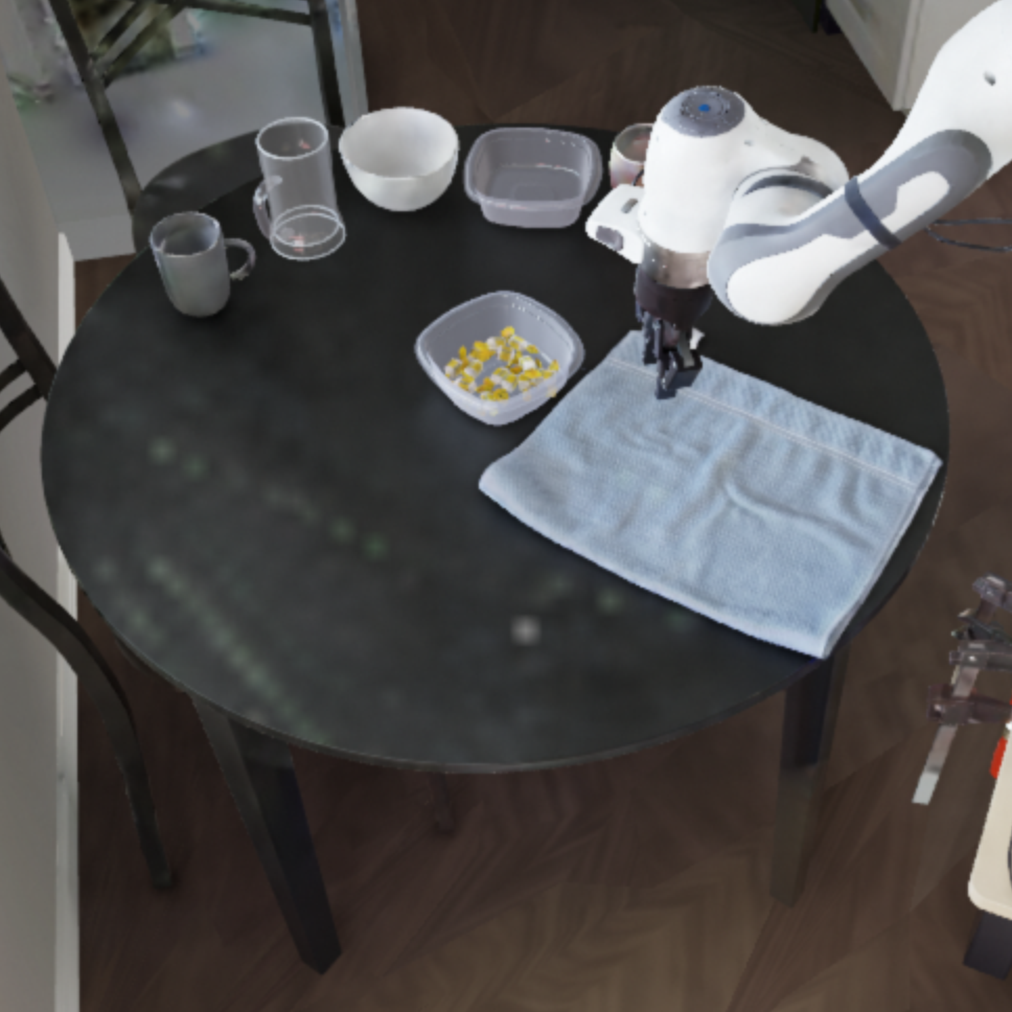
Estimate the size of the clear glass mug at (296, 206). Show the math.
Actual size ≈ 17.8 cm
Opposite edges: (281, 119), (306, 259)
Size in the image = √((306 - 281)² + (259 - 119)²) = 142 px
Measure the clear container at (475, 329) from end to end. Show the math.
Actual size ≈ 16.3 cm
Opposite edges: (454, 307), (547, 400)
Size in the image = √((547 - 454)² + (400 - 307)²) = 132 px
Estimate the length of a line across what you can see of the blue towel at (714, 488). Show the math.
Actual size ≈ 42.7 cm
Opposite edges: (546, 416), (886, 562)
Size in the image = √((886 - 546)² + (562 - 416)²) = 370 px
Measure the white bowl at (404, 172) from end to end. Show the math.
Actual size ≈ 14.8 cm
Opposite edges: (343, 159), (457, 159)
Size in the image = 457 - 343 = 114 px
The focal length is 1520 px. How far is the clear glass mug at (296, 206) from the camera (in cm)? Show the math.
Depth = focal length · actual size / size in the image = 1520 · 17.8 / 142 = 190.5 cm
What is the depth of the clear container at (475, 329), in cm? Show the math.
Depth = focal length · actual size / size in the image = 1520 · 16.3 / 132 = 187.7 cm
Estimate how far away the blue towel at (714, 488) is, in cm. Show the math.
Depth = focal length · actual size / size in the image = 1520 · 42.7 / 370 = 175.4 cm
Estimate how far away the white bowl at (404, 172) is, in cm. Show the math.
Depth = focal length · actual size / size in the image = 1520 · 14.8 / 114 = 197.3 cm
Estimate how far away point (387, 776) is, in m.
2.292
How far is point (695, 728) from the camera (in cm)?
150.0
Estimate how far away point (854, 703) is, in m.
2.398
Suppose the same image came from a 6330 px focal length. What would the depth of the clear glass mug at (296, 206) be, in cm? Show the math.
Depth = focal length · actual size / size in the image = 6330 · 17.8 / 142 = 793.5 cm
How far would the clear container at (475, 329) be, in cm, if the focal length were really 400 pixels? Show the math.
Depth = focal length · actual size / size in the image = 400 · 16.3 / 132 = 49.4 cm
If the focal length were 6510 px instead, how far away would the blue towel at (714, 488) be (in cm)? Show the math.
Depth = focal length · actual size / size in the image = 6510 · 42.7 / 370 = 751.3 cm
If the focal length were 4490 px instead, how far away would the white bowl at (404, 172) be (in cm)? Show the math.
Depth = focal length · actual size / size in the image = 4490 · 14.8 / 114 = 582.9 cm
